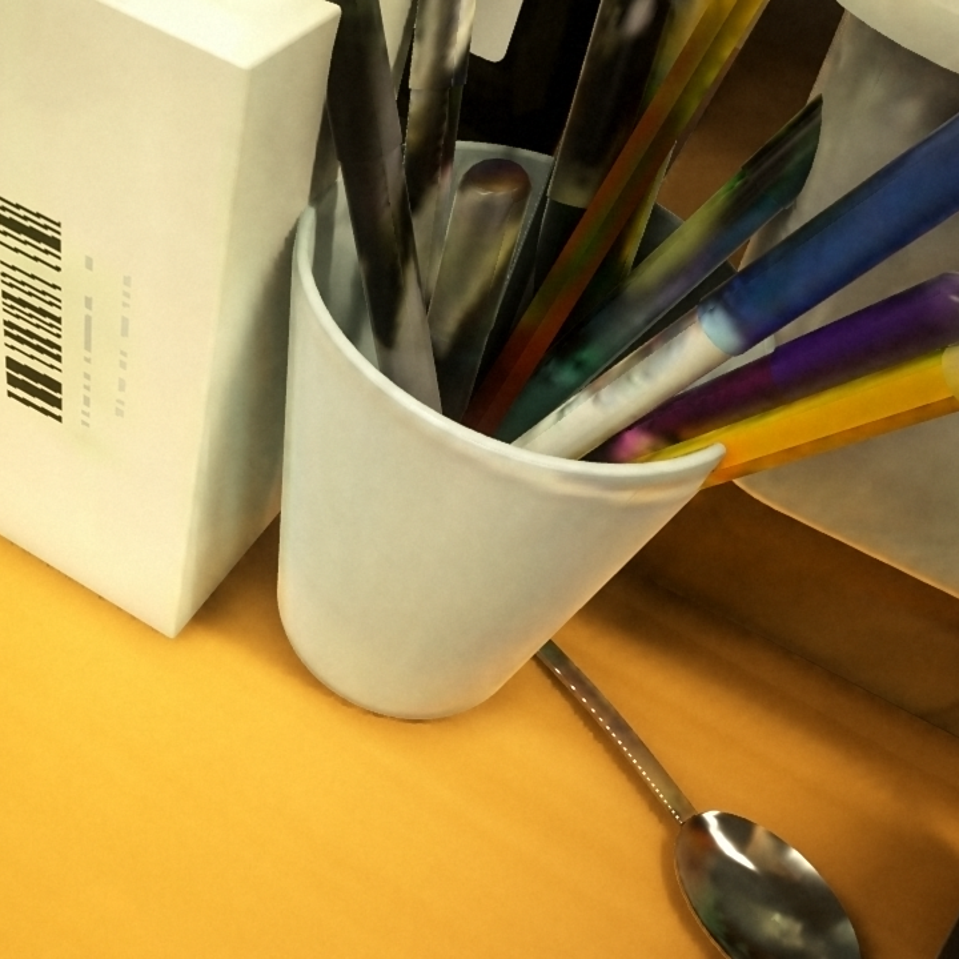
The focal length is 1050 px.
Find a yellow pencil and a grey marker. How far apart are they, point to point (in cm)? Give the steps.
Yellow pencil: pixel (775, 440), depth: about 13.7 cm
Grey marker: pixel (469, 241), depth: about 15.3 cm
Offset in the image plane: about 4.8 cm
Depth offset = 15.3 - 13.7 = 1.6 cm
Total distance = sqrt(offset in the image plane^2 + depth offset^2) = sqrt(4.8^2 + 1.6^2) = 5.1 cm
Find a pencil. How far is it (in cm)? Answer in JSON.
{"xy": [679, 88], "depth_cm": 15.8}
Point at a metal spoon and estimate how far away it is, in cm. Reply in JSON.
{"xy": [761, 897], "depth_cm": 20.1}
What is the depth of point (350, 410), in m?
0.15
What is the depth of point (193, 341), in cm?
15.7
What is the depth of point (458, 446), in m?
0.14
